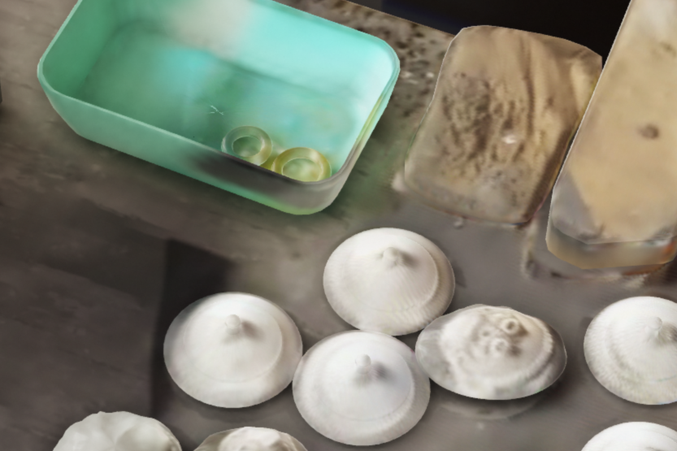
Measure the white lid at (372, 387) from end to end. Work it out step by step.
Actual size ≈ 3.0 cm
Edges: (292, 387), (429, 387)
Size in pixels = 429 - 292 = 137 px
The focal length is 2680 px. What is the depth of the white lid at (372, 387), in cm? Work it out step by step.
Depth = focal length × actual size / size in pixels = 2680 × 3.0 / 137 = 58.7 cm
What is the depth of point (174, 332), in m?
0.588
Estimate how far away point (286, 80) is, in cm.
62.9
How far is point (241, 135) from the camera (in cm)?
61.7
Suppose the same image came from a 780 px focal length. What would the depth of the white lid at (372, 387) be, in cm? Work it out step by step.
Depth = focal length × actual size / size in pixels = 780 × 3.0 / 137 = 17.1 cm
